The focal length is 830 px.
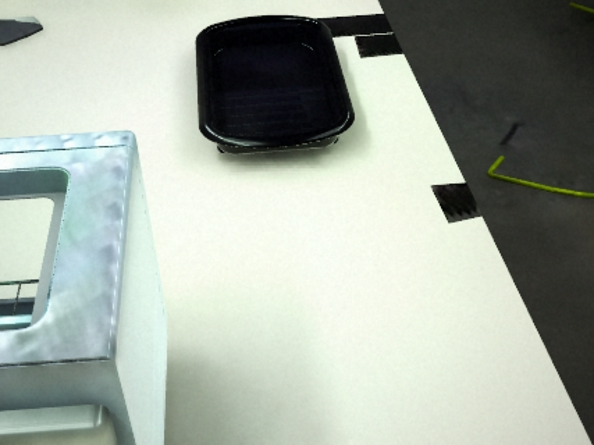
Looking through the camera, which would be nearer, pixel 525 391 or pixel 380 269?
pixel 525 391

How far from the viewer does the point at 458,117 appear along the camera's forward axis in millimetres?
2197

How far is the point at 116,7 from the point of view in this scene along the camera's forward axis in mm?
1058

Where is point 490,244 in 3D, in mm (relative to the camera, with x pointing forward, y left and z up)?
(720, -167, -19)

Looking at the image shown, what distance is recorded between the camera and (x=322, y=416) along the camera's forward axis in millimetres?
588

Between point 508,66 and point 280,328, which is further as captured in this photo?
point 508,66

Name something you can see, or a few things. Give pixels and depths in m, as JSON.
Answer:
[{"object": "black baking tray", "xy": [270, 99], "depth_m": 0.889}]

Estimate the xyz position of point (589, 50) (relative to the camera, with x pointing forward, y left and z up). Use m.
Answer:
(2.444, -0.854, 0.502)

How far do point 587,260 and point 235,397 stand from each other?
4.450ft

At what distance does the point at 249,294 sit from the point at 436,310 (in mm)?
151

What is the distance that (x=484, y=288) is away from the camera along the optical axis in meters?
0.680

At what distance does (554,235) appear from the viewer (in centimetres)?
184.4

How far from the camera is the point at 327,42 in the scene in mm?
918

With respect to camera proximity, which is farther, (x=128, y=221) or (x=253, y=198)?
(x=253, y=198)

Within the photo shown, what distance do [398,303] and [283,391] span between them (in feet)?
0.412

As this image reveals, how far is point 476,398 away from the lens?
59.9cm

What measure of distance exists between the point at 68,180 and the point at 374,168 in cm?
39.0

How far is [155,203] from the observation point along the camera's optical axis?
2.511 feet
